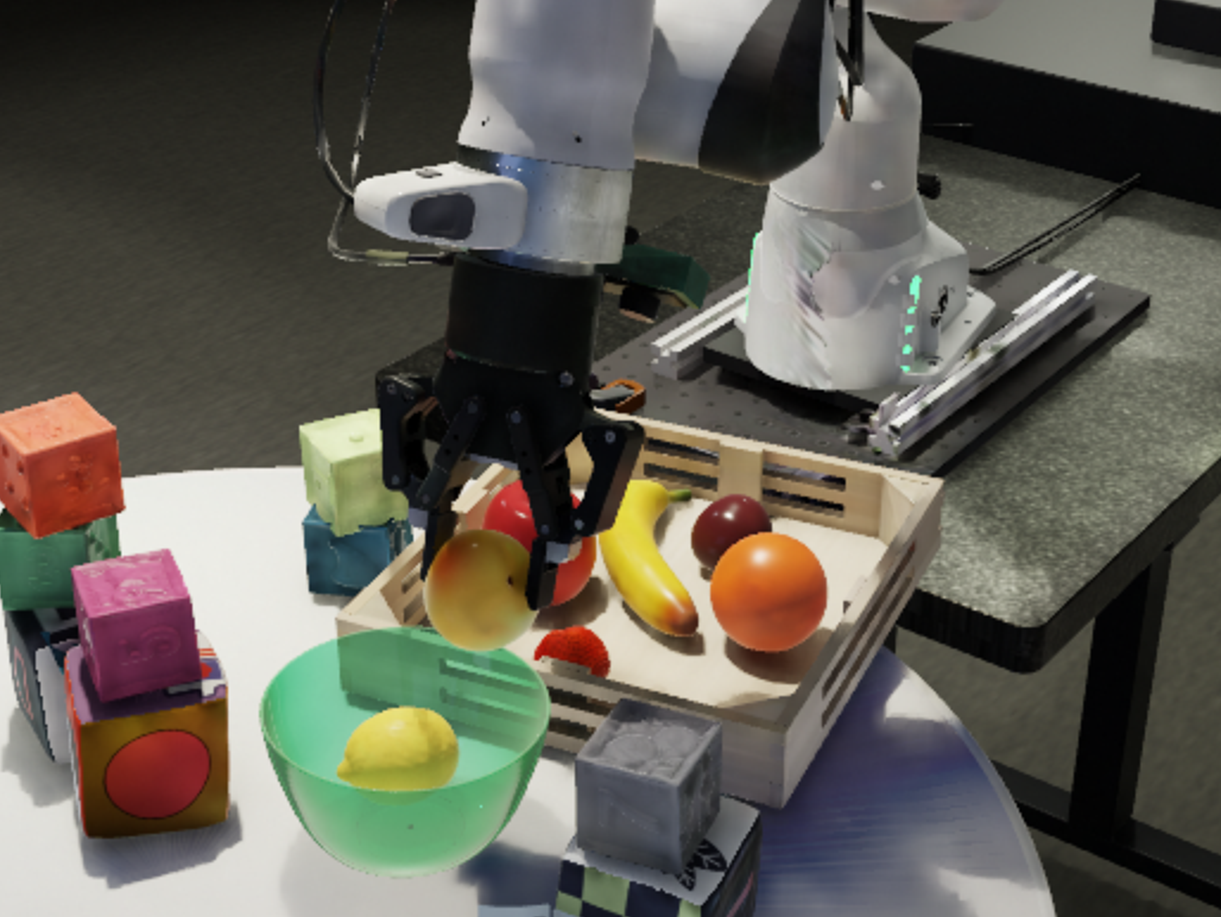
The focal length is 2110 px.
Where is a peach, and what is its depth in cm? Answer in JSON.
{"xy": [462, 587], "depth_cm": 104.3}
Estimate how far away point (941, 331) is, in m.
1.661
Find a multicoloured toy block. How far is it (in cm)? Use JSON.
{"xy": [127, 785], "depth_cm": 111.1}
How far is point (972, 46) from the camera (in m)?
2.144
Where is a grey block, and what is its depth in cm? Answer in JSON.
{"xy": [642, 799], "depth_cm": 98.2}
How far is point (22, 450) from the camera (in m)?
1.124
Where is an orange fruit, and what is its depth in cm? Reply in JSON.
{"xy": [785, 611], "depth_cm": 124.6}
